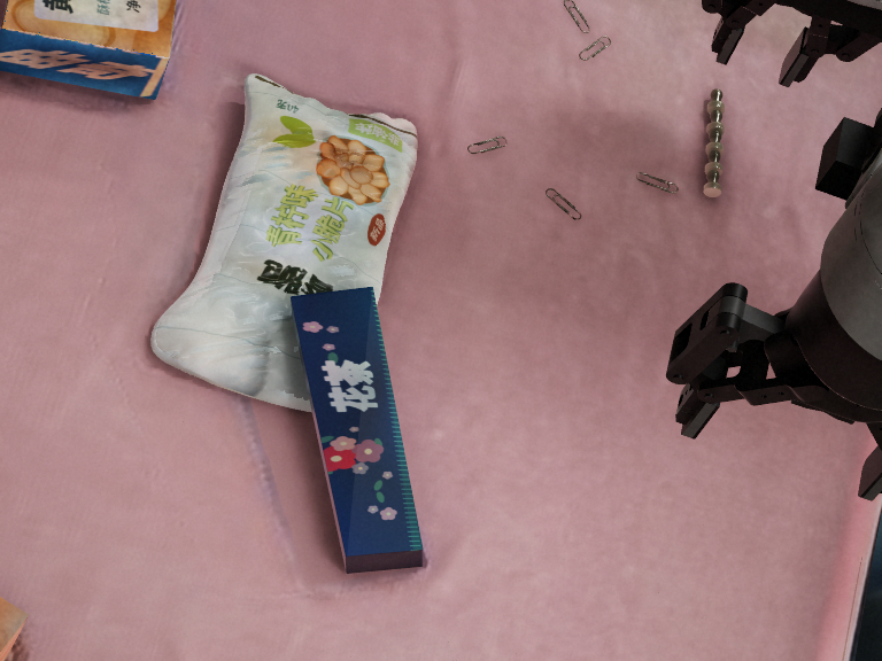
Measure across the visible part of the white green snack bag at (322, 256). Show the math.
Actual size ≈ 10.6 cm
Endpoints: (216, 217), (382, 278)
Size in the image = √((382 - 216)² + (278 - 217)²) = 177 px
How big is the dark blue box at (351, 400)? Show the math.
Actual size ≈ 16.6 cm
Endpoints: (330, 291), (384, 570)
Size in the image = √((384 - 330)² + (570 - 291)²) = 284 px
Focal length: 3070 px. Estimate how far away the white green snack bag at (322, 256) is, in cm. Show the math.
Distance = focal length · actual size / size in the image = 3070 · 10.6 / 177 = 183.9 cm
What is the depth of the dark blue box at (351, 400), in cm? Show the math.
Distance = focal length · actual size / size in the image = 3070 · 16.6 / 284 = 179.4 cm
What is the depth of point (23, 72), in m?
1.865
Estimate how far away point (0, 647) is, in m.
1.618
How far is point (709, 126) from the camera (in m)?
1.976
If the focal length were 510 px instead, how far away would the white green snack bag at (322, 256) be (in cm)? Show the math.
Distance = focal length · actual size / size in the image = 510 · 10.6 / 177 = 30.5 cm
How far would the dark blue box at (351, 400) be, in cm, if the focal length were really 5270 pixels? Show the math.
Distance = focal length · actual size / size in the image = 5270 · 16.6 / 284 = 308.0 cm
